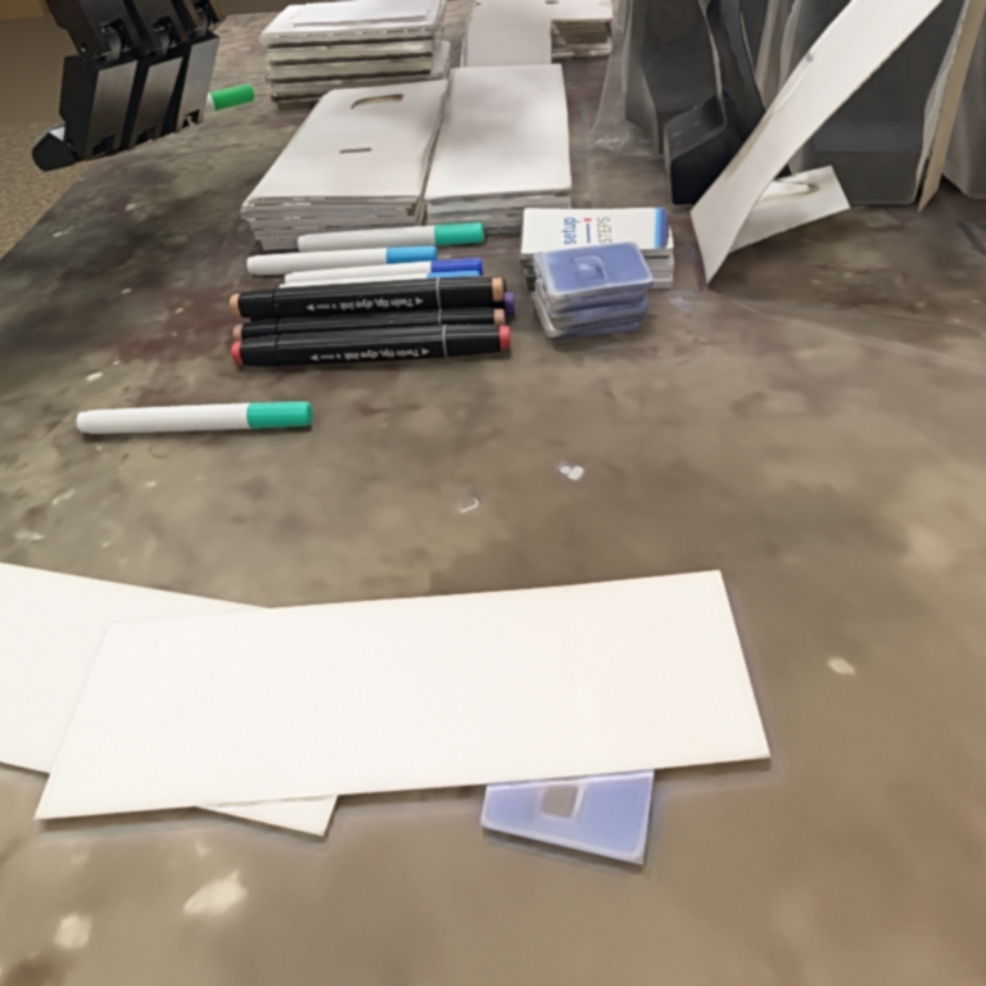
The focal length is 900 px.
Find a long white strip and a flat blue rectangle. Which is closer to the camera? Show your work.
Long white strip: pixel (827, 76), depth ≈ 48.5 cm
Flat blue rectangle: pixel (579, 813), depth ≈ 29.8 cm
Comparison: 29.8 < 48.5
Answer: flat blue rectangle
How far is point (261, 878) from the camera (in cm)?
29.4
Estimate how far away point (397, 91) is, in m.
0.774
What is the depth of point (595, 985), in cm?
26.2
